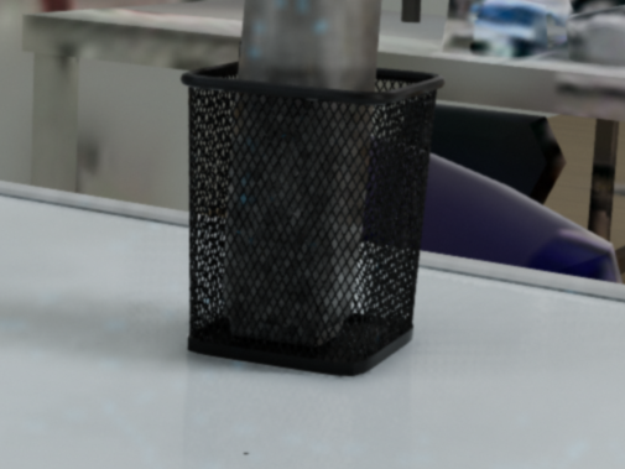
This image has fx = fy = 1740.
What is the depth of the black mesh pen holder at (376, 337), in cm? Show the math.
Physical size ≈ 10.6 cm
Edge pixels: (301, 371), (312, 86)
Size in the image = √((312 - 301)² + (371 - 86)²) = 285 px
Distance = focal length · physical size / size in the image = 1740 · 10.6 / 285 = 64.7 cm
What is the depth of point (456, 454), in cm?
56.0
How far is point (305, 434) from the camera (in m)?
0.571
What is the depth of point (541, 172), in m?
2.335
